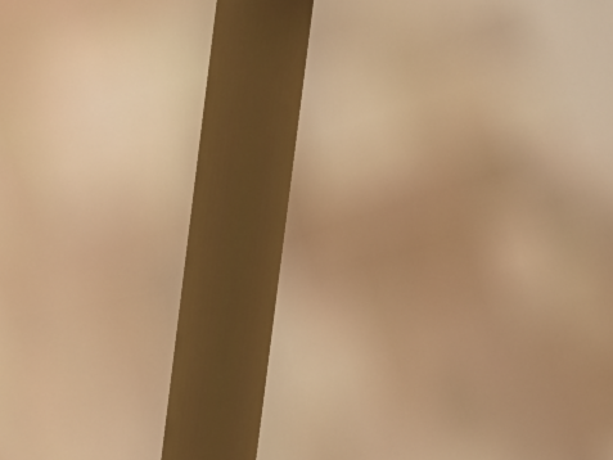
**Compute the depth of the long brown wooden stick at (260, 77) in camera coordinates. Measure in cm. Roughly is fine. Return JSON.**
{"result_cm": 11}

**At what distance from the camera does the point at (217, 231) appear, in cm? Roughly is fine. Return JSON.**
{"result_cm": 11}

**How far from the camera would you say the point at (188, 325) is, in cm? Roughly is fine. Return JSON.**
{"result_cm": 11}

